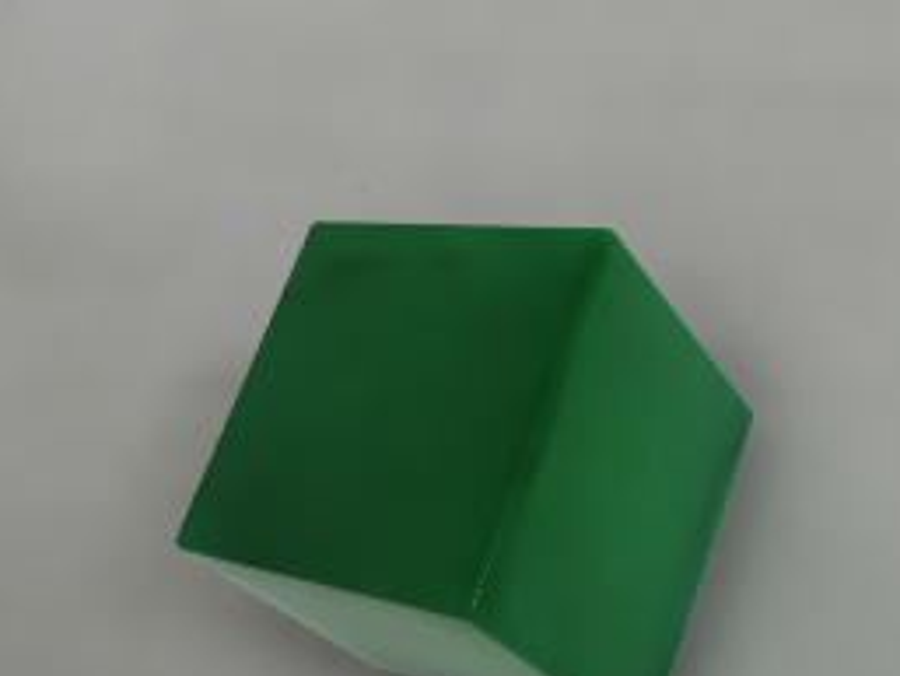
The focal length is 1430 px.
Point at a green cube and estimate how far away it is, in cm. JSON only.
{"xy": [446, 397], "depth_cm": 17.2}
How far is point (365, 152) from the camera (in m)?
0.280
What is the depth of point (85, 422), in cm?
29.2
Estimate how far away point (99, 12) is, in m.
0.363
